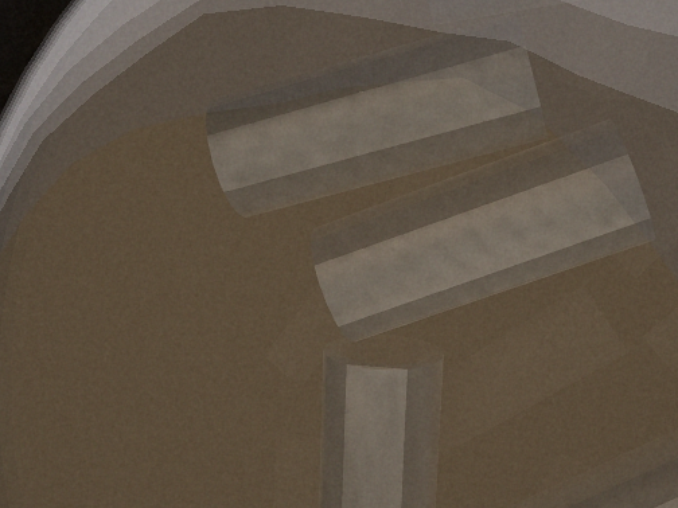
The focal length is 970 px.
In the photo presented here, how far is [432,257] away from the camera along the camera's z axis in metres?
0.13

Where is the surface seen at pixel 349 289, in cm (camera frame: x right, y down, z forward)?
(0.1, 0.5, 12.9)

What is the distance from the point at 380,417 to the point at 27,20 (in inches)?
2.68

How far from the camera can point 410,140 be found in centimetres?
12.5

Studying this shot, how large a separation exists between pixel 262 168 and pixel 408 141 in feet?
0.06

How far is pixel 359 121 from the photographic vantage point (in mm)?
125

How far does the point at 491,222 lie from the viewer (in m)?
0.12

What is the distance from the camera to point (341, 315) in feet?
0.43

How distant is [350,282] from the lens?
0.423ft

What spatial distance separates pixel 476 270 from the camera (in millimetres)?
126

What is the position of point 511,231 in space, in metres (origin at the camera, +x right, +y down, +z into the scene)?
(0.022, -0.003, 0.124)

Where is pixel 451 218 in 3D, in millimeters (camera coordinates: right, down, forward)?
(15, -5, 126)

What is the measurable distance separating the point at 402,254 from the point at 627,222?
0.03 meters

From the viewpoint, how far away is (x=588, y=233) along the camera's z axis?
123mm

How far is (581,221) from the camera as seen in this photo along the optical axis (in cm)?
12.2
